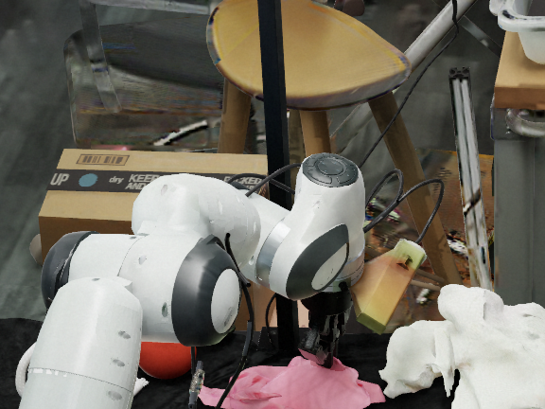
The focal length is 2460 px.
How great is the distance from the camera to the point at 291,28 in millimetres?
4317

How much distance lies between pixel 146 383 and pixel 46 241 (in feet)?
1.97

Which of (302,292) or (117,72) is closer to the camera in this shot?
(302,292)

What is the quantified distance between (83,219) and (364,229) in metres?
0.77

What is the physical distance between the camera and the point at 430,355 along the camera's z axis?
3.20 m

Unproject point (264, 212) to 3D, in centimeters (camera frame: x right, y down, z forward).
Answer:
(-1.0, 1.0, 295.8)

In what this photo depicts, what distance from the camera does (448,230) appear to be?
5.09m

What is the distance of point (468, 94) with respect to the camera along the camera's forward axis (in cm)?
447.4

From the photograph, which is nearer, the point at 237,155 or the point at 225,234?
the point at 225,234

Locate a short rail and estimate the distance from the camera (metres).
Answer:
(470, 156), 4.544 metres

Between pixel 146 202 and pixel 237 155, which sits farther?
pixel 237 155

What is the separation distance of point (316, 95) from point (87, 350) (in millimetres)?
1701

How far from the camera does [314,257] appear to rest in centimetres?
292.7

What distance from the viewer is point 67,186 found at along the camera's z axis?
3.85 m

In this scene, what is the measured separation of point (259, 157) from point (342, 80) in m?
0.33

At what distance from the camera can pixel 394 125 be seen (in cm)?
424.0

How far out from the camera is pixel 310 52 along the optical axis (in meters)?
4.26

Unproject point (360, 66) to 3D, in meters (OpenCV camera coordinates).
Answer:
(0.151, -0.234, 4.189)
